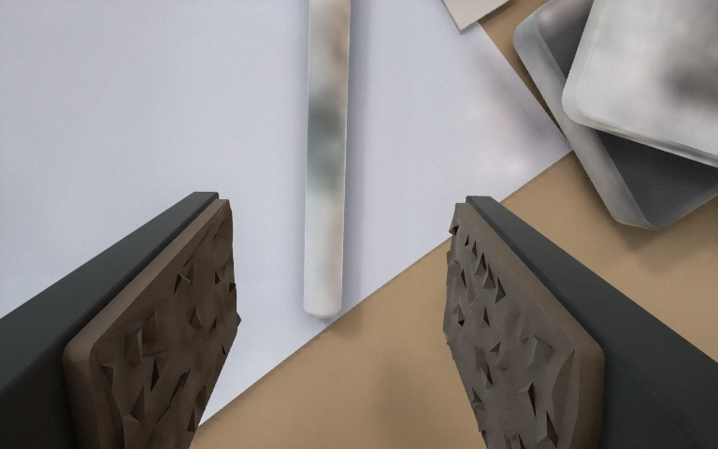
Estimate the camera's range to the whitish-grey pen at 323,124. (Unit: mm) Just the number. 120
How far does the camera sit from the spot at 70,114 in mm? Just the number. 128
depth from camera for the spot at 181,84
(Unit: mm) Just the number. 128
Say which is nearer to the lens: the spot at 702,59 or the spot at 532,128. spot at 702,59
